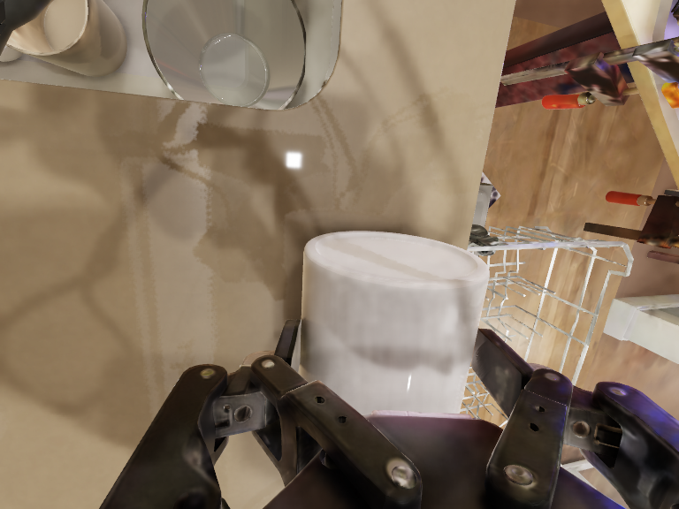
Depth check: is the dishwasher rack at <486, 244> in front of the spot at <395, 313> from the camera's point of view?
no
Camera-to-spot at <667, 147> range, in millimetres? Leave out the unit.
426
What distance is the spot at <610, 3> from the camera at, in millimetres? Leave out the unit.
342
Work out which of the spot at <422, 221> and the spot at <250, 161> is closer to the camera.
spot at <250, 161>
